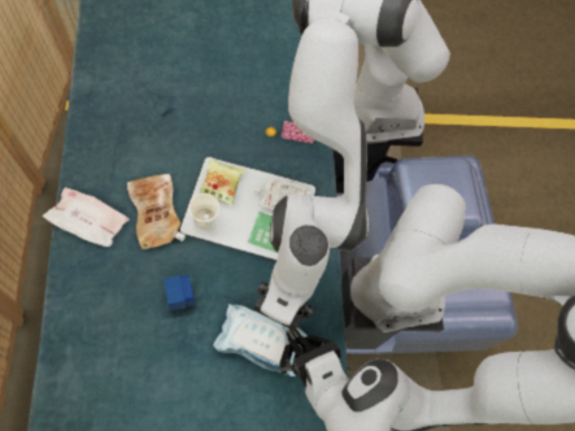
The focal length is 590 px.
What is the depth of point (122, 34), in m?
1.694
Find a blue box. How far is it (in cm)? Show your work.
Pixel: (177, 299)
Opposite edges: (175, 276), (182, 308)
Size in the image = sqrt((182 - 175)^2 + (308 - 276)^2) = 33 px
Actual size ≈ 7.8 cm
Depth = focal length * actual size / size in the image = 590 * 7.8 / 33 = 139.5 cm
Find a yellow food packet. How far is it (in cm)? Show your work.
Pixel: (221, 177)
Opposite edges: (205, 176), (237, 187)
Size in the image = sqrt((237 - 205)^2 + (187 - 176)^2) = 34 px
Actual size ≈ 8.6 cm
Depth = focal length * actual size / size in the image = 590 * 8.6 / 34 = 149.2 cm
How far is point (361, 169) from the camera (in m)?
1.045
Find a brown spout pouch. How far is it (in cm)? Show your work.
Pixel: (152, 231)
Opposite edges: (137, 214), (172, 207)
Size in the image = sqrt((172 - 137)^2 + (214 - 207)^2) = 36 px
Actual size ≈ 8.8 cm
Depth = focal length * actual size / size in the image = 590 * 8.8 / 36 = 144.2 cm
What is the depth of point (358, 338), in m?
1.565
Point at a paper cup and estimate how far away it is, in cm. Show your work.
Pixel: (196, 212)
Opposite edges: (197, 194), (212, 224)
Size in the image = sqrt((212 - 197)^2 + (224 - 194)^2) = 34 px
Actual size ≈ 8.2 cm
Depth = focal length * actual size / size in the image = 590 * 8.2 / 34 = 142.3 cm
